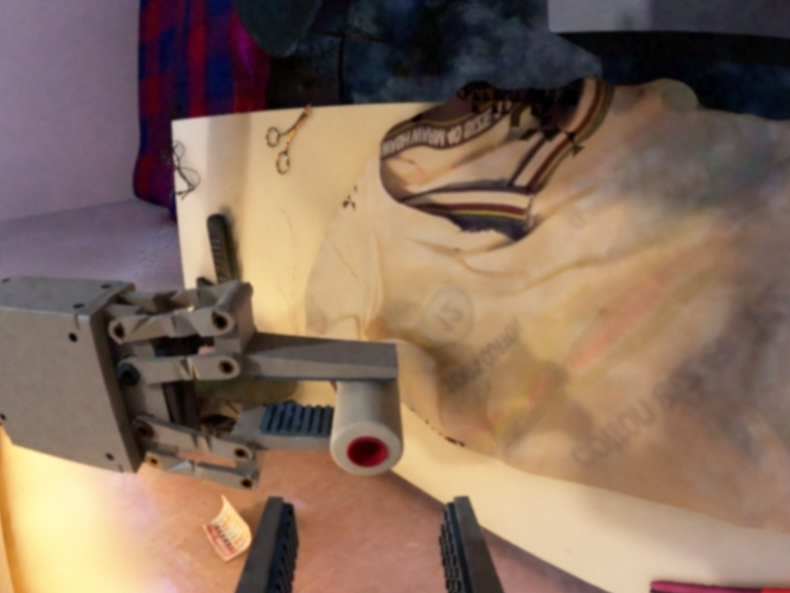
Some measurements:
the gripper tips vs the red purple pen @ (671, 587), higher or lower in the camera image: higher
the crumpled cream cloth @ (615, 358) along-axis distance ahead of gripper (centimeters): 11
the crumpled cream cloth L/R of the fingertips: right
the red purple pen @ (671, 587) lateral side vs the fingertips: right
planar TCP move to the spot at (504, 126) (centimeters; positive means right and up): (9, 11)
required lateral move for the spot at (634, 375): right
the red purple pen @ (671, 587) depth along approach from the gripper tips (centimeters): 5
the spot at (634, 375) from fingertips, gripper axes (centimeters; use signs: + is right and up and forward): (15, -2, 10)
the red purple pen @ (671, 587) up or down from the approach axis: down
